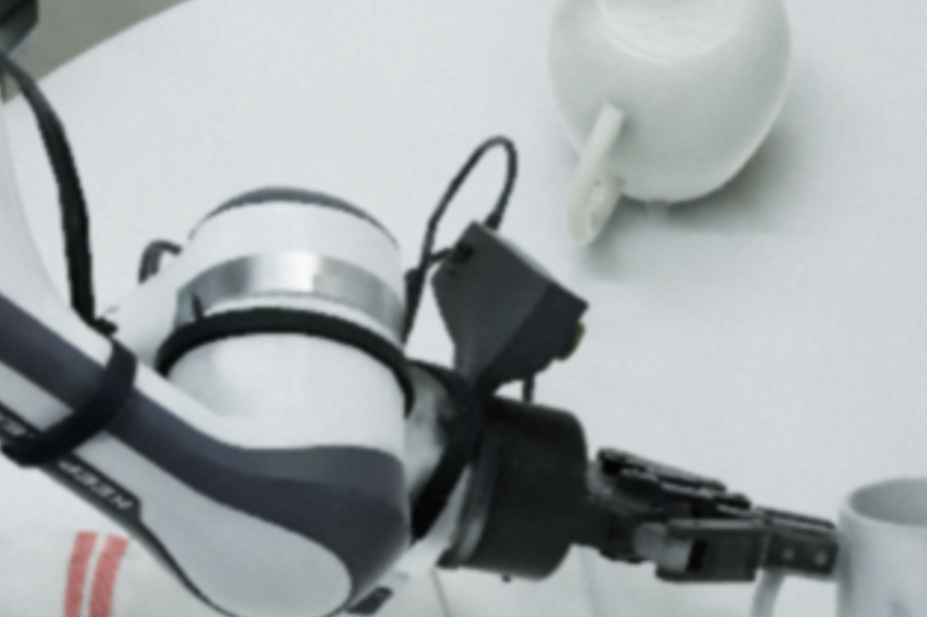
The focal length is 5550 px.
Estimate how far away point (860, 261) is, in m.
2.594
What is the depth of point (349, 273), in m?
2.231
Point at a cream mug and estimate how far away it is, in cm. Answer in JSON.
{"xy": [639, 116], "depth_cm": 254.9}
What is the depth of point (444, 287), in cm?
238.8
